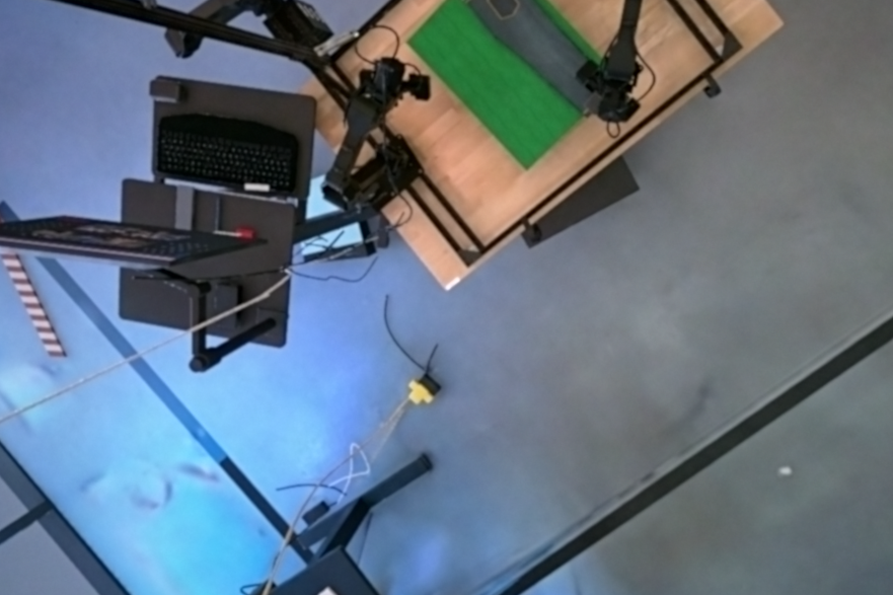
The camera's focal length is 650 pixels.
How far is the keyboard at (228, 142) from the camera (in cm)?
195.0
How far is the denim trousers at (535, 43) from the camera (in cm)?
171.6
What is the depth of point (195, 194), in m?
1.91
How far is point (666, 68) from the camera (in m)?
1.81
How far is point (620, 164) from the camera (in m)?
2.24
